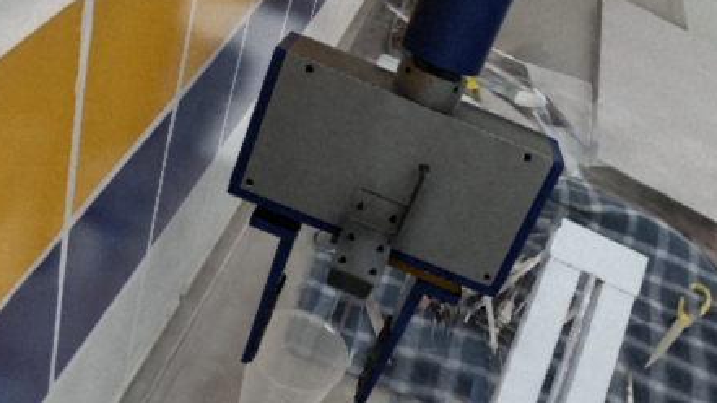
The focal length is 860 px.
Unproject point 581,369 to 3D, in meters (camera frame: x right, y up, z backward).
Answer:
(0.121, -0.091, -0.463)

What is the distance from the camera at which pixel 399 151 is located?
0.434 m

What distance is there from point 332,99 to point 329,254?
1.224 feet

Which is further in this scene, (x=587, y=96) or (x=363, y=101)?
(x=587, y=96)

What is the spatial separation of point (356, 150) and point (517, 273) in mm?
445

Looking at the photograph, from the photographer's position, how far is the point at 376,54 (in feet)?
3.619

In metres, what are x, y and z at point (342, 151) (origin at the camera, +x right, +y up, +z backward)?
(-0.008, 0.025, -0.438)

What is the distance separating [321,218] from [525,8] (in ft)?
3.307

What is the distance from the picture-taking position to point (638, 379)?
2.615 feet

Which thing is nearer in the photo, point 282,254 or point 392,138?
point 392,138

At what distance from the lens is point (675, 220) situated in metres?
1.038

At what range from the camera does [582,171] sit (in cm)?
105.3

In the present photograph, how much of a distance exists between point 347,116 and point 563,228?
0.158 m

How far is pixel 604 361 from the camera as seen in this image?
18.42 inches

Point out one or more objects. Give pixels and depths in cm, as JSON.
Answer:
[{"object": "yellow handled scissors", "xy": [685, 317], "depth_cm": 87.8}, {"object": "clear plastic cup", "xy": [312, 368], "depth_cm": 62.7}]

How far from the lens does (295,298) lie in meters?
0.739

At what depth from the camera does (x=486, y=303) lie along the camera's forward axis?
0.788m
